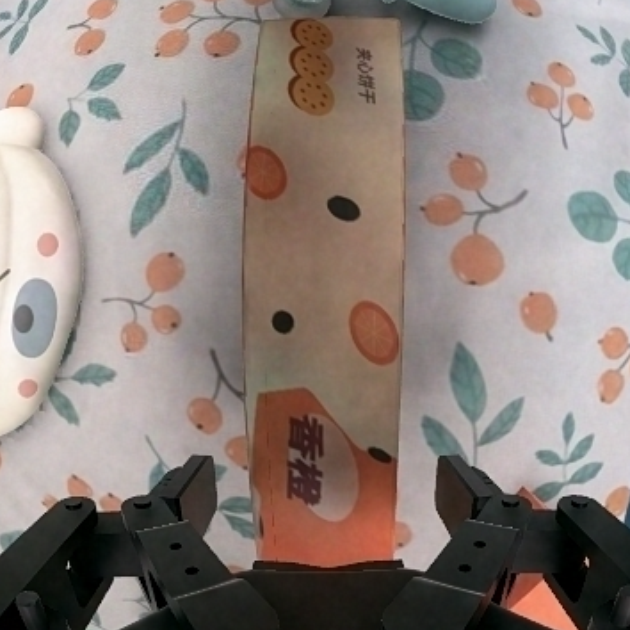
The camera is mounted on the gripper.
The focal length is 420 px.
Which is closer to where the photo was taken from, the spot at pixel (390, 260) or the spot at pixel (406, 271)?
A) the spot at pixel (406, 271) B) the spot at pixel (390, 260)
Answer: B)
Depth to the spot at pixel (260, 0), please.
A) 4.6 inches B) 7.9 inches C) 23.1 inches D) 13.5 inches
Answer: B)
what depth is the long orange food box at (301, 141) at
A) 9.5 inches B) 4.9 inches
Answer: B)
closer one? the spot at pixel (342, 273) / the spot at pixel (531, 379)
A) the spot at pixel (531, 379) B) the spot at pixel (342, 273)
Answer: B)
